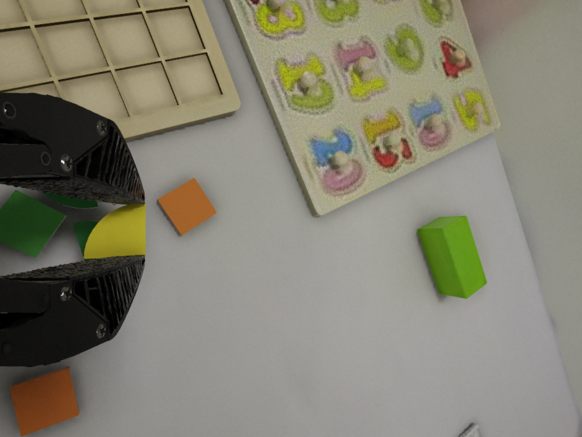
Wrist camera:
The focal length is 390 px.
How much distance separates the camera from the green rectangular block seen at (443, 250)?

about 0.313 m

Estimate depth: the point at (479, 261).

about 0.319 m

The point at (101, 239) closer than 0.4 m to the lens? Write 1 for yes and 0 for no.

1

